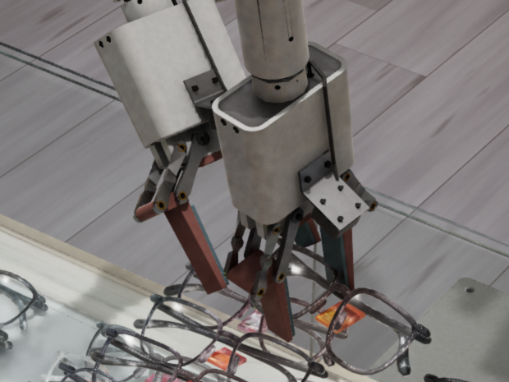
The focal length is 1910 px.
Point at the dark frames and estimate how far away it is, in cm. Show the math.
Location: (353, 342)
Edges: (326, 347), (365, 287)
Span in pixels = sqrt((365 - 326)^2 + (347 - 287)^2) = 72 px
Physical span: about 5.0 cm
Distance = focal length * physical span / span in pixels = 1910 * 5.0 / 72 = 132.6 cm
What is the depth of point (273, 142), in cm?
116.1
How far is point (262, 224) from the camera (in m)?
1.210
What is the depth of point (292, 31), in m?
1.129
